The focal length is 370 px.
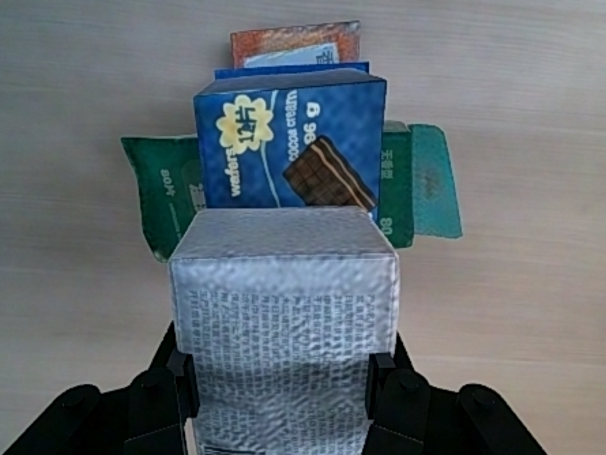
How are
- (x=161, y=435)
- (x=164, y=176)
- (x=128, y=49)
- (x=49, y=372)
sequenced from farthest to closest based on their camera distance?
(x=49, y=372)
(x=128, y=49)
(x=164, y=176)
(x=161, y=435)

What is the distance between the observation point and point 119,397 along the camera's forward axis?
10.5 cm

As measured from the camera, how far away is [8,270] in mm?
410

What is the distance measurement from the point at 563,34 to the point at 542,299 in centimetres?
27.9

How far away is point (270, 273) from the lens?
0.343ft

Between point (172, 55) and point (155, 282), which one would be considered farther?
point (155, 282)

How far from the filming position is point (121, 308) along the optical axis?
43.2cm

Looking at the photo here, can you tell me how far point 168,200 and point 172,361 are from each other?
0.151 metres

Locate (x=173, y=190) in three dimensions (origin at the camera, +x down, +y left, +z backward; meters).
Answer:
(-0.024, 0.083, -0.240)

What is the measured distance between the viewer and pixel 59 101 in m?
0.342

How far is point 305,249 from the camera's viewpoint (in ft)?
0.348

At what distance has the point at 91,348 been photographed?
454 mm

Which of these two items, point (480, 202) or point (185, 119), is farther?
point (480, 202)

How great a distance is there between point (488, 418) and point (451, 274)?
349 millimetres

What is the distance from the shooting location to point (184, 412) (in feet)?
0.369

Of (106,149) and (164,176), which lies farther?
(106,149)

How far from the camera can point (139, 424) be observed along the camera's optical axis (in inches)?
3.62

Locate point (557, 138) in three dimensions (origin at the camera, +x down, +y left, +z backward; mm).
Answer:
(-86, -246, -363)

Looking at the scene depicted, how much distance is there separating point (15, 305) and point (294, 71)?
0.418m

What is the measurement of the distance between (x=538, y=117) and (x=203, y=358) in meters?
0.378

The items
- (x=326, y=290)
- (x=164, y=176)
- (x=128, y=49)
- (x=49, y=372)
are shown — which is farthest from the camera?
(x=49, y=372)

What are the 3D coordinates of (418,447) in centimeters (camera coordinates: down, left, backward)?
(4.8, -2.5, -8.2)

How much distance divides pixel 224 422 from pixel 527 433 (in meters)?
0.090
